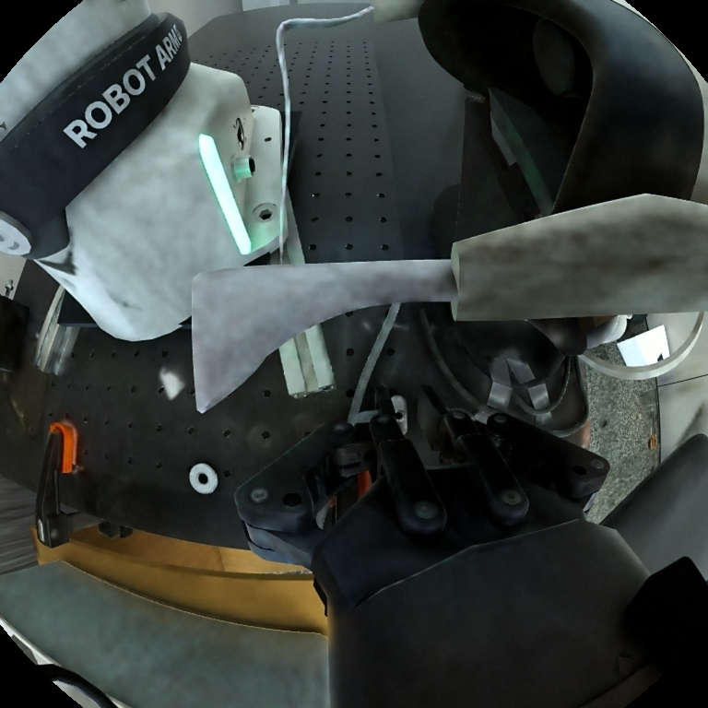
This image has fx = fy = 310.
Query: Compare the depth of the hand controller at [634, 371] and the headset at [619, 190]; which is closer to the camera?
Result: The headset
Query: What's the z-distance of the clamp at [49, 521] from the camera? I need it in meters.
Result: 0.120 metres
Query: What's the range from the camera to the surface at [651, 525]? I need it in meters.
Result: 0.182 metres
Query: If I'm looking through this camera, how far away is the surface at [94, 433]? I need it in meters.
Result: 0.166 metres
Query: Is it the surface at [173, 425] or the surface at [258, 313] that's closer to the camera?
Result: The surface at [258, 313]
